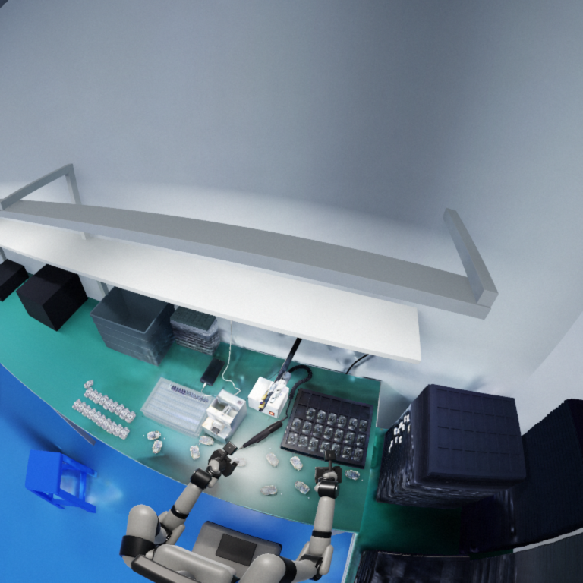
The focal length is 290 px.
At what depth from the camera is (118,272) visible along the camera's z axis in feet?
3.931

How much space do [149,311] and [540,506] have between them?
6.823ft

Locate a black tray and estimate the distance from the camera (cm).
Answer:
(352, 408), 135.9 cm

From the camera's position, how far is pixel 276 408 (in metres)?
1.246

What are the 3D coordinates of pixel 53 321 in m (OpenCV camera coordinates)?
(-1.564, 0.197, 1.491)

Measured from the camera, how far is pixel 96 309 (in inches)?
54.37

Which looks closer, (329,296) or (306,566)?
(306,566)

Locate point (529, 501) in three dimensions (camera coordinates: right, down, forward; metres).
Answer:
(0.803, 0.708, 0.577)

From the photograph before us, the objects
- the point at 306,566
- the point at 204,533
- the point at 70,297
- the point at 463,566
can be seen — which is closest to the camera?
the point at 306,566

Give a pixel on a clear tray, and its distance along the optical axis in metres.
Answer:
(177, 411), 1.236 metres

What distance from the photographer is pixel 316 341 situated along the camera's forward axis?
1023mm

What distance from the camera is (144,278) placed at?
118.0cm

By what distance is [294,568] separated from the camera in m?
0.511

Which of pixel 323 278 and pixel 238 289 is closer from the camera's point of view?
pixel 323 278

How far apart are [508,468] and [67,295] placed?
247.8 centimetres

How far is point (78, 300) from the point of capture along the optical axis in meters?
1.704

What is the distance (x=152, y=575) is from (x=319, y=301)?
1039 millimetres

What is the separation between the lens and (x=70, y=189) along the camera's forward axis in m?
1.205

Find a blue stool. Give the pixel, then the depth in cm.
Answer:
(40,467), 107.3 cm

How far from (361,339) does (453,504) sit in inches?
34.28
